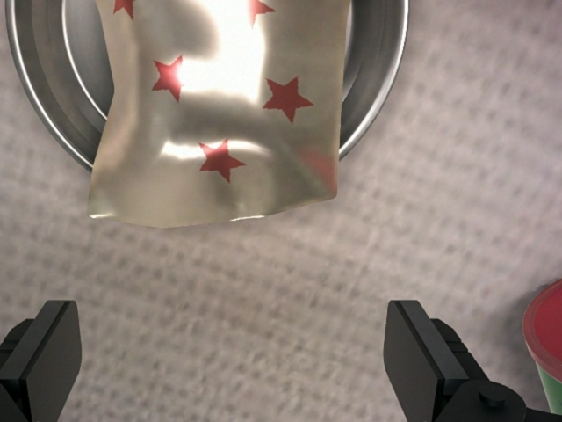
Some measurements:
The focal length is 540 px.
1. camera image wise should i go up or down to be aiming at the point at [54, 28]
up
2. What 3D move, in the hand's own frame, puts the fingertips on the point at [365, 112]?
49 millimeters to the right / 49 millimeters up / 65 millimeters forward
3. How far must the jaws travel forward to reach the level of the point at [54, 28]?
76 millimeters
